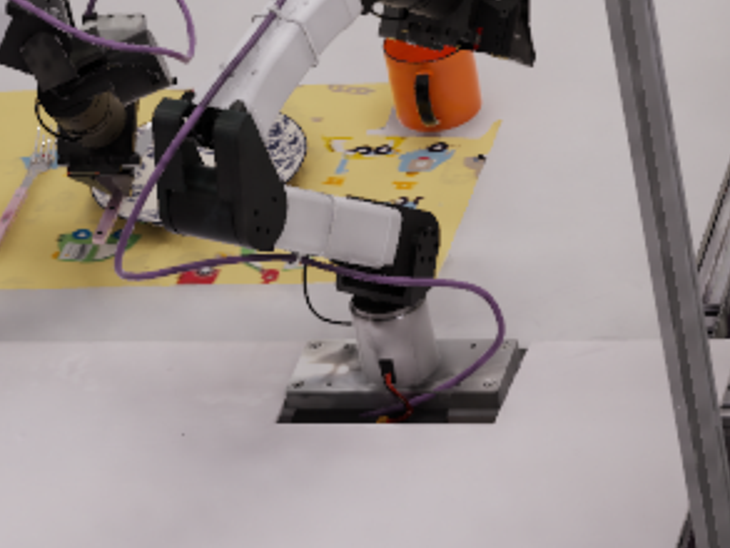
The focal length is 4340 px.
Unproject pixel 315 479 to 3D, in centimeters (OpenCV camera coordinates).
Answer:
(-4.4, 18.0, 380.5)

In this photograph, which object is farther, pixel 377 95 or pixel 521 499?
pixel 377 95

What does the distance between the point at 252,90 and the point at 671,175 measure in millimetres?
463

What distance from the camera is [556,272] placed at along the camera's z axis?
4.021 meters

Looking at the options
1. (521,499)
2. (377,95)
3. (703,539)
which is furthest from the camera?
(377,95)

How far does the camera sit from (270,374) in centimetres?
395.7

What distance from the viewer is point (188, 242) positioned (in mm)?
4178

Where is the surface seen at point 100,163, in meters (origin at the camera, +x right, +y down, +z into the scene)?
(-0.248, -0.104, 4.071)

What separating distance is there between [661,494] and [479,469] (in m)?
0.172

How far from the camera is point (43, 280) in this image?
416.7 centimetres

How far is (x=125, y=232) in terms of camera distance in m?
3.603

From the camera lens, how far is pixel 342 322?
3.894 meters

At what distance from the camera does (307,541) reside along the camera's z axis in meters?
3.728

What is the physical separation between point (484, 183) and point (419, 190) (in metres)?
0.063

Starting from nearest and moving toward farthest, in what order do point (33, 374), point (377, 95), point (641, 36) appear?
1. point (641, 36)
2. point (33, 374)
3. point (377, 95)

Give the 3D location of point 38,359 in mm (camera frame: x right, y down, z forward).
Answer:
(-304, 80, 4047)

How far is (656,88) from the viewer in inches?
127.82

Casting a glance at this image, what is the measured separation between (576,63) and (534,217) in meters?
0.283

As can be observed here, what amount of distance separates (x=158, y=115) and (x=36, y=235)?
0.648 meters

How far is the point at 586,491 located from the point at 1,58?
680 mm

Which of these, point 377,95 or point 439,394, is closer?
point 439,394

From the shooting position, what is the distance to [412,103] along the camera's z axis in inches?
167.54

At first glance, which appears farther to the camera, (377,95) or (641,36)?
(377,95)
